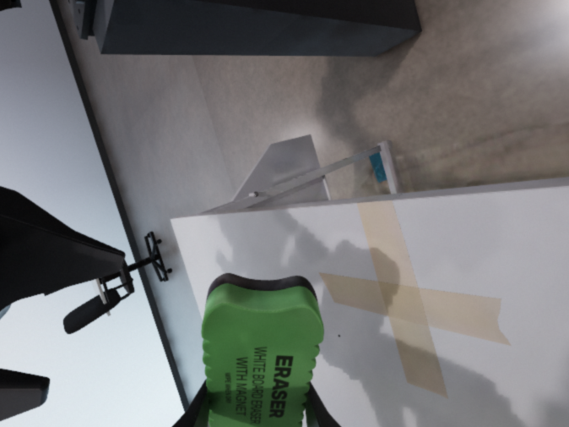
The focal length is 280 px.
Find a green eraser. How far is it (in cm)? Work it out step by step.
Location: (259, 342)
Edges: (202, 356), (315, 360)
Apparent size = sqrt((315 - 202)^2 + (360 - 356)^2) = 113 px
Actual size ≈ 5.4 cm
Distance = focal length * actual size / apparent size = 280 * 5.4 / 113 = 13.4 cm
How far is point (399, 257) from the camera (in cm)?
17.0
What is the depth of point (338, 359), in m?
0.241
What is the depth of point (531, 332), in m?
0.129
